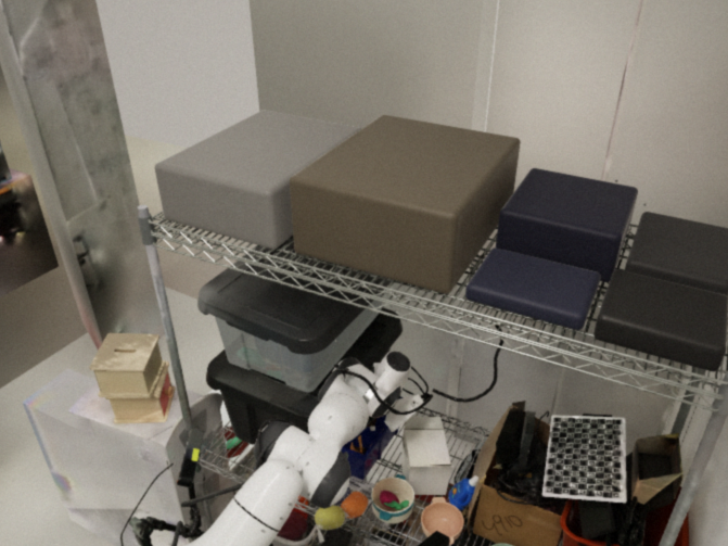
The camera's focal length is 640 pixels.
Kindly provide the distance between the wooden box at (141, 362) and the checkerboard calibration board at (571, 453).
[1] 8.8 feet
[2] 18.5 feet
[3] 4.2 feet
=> 3
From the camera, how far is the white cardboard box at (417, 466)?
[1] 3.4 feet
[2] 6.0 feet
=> 2
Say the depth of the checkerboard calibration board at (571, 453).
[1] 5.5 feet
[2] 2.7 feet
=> 1
